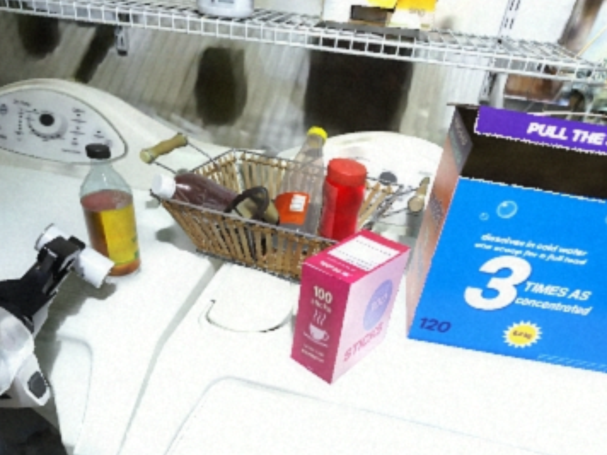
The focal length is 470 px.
Along the optical axis, what's the offset from the blue detergent box located at [497, 276] to the wicker wire basket located at [171, 207] in m?
Answer:
0.174
Quick one: depth of the spot at pixel [96, 113] in m?
Answer:
1.001
What's the spatial distance between the spot at pixel [181, 157] and the sweetener box located at [328, 316] in m?
Answer:
0.577
Depth estimate for the sweetener box located at [328, 316], please. Measure in m.
Answer:
0.518
How far from the camera would you say the spot at pixel [181, 157] is in m?
Answer:
0.973
What's the depth to the spot at pixel [377, 118] in m?
Answer:
1.218
Depth-wise, the spot at pixel [43, 147] or the spot at pixel [234, 116]: which comes first?
Answer:
spot at pixel [43, 147]
